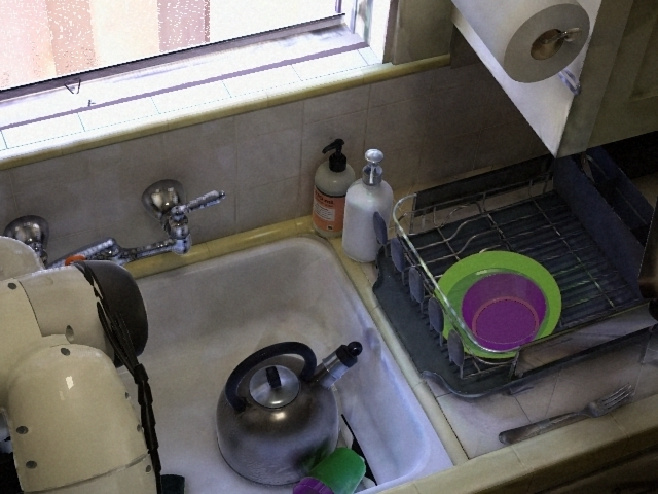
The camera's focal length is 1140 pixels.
far object the dish rack located at (610, 318) vs pixel (231, 311): pixel (231, 311)
the steel kettle located at (306, 432) depth estimate: 1.68 m
viewer distance to pixel (423, 100): 1.79 m
the kettle lid located at (273, 384) distance to camera: 1.67 m
